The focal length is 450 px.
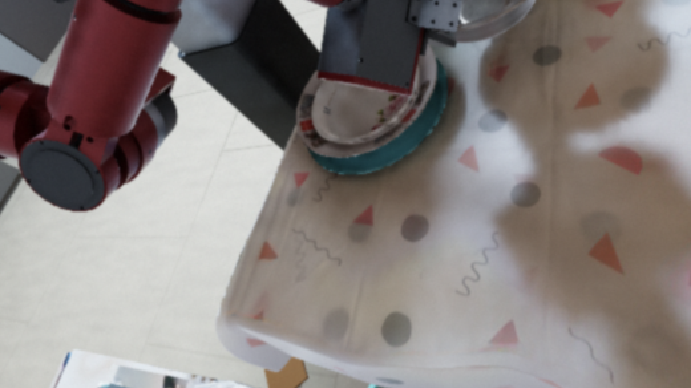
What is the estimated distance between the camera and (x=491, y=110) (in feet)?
1.669

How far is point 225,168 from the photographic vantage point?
1.926 metres

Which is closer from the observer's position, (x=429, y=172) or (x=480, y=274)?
(x=480, y=274)

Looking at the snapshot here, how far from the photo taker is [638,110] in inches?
16.71

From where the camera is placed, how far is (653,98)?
422 millimetres

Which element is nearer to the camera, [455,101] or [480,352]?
[480,352]

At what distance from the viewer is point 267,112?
947 millimetres

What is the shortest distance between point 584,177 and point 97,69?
0.420 meters

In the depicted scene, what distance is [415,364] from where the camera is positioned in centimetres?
42.4

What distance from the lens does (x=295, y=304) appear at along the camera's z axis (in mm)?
520

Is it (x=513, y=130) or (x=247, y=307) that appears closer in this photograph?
(x=513, y=130)

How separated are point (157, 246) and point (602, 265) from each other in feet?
5.949

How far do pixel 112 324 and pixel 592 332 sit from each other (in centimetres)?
184.3

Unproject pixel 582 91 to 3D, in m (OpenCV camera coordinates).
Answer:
(0.252, -0.110, 0.464)

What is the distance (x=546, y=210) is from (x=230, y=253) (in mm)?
1398

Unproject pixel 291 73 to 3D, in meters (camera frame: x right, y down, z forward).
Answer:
(-0.106, -0.239, 0.883)

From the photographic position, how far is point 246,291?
0.565m
